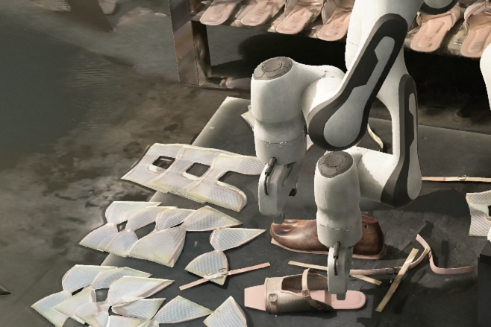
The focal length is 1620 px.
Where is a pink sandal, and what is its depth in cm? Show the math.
Position in the image: (301, 290)
Endpoints: (303, 271), (305, 310)
Size in the image = √((305 − 303)² + (310 − 271)²) = 39 px
Physical size ≈ 8.0 cm
Distance = focal length × physical size / size in the image = 1620 × 8.0 / 39 = 332.3 cm
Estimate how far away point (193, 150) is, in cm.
381.7
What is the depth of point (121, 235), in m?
3.570
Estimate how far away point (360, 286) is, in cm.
334.2
